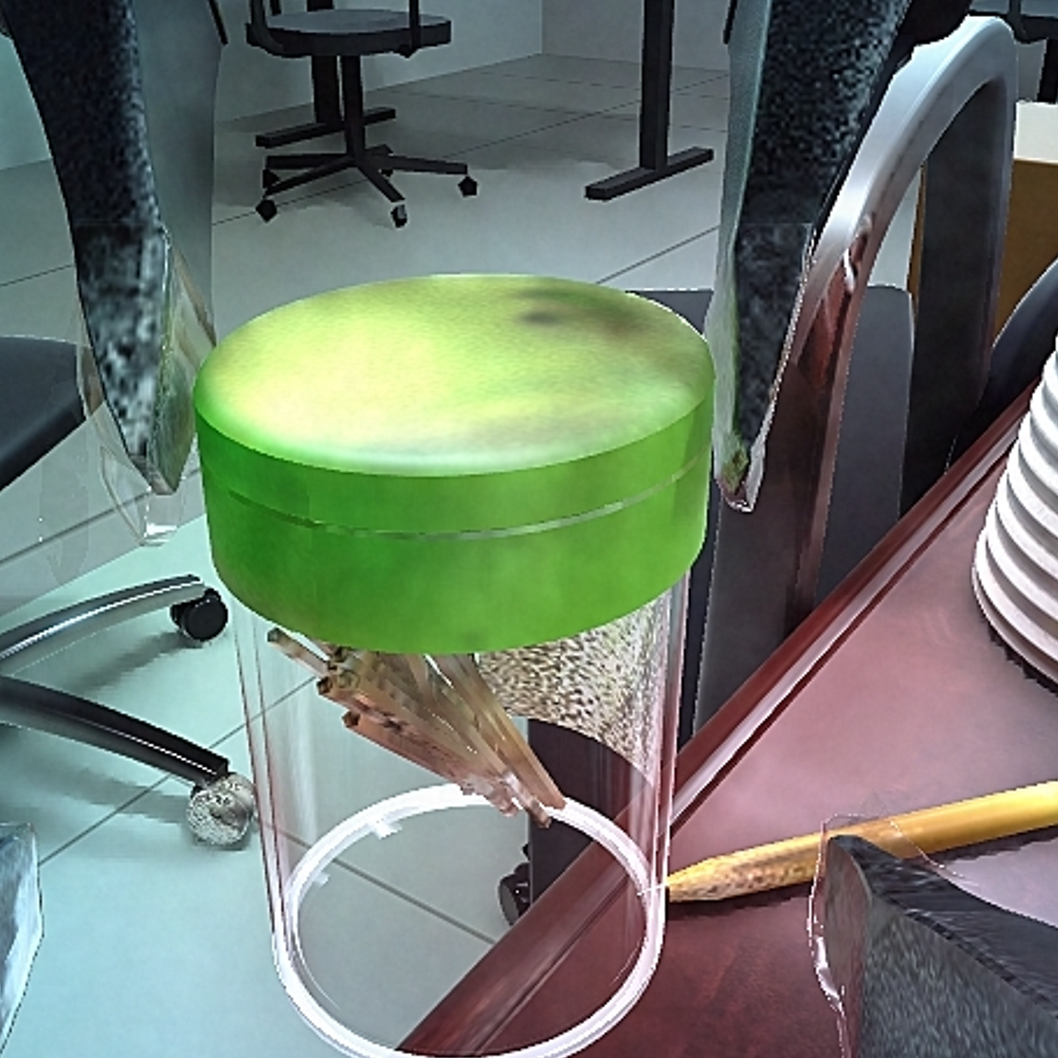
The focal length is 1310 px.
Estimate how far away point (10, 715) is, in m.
1.349
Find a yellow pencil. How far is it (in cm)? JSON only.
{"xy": [977, 815], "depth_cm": 29.7}
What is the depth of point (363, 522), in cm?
10.7
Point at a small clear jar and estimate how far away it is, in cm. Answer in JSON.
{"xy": [510, 821], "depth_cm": 12.4}
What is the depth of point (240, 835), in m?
1.316
